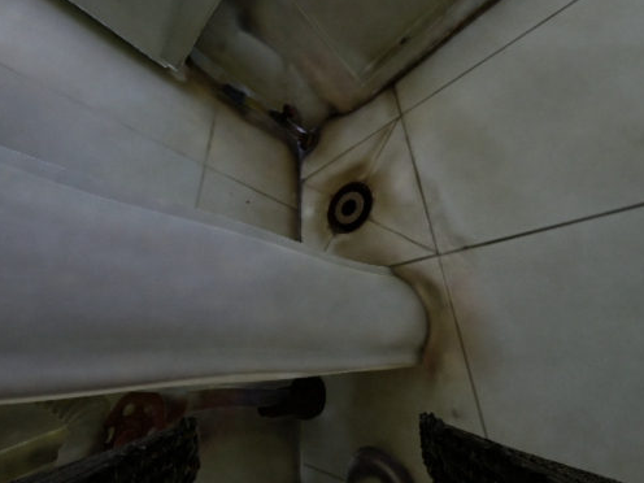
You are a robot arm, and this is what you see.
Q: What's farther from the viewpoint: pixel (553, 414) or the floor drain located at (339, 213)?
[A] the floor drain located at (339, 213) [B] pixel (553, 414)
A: A
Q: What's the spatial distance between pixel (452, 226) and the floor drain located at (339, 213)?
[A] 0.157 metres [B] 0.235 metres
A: B
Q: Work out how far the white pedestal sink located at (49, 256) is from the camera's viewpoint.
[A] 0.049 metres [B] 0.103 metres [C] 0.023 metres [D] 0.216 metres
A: B
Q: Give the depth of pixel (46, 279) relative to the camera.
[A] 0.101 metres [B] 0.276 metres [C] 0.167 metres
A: A
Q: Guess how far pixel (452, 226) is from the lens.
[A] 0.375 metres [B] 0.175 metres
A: A
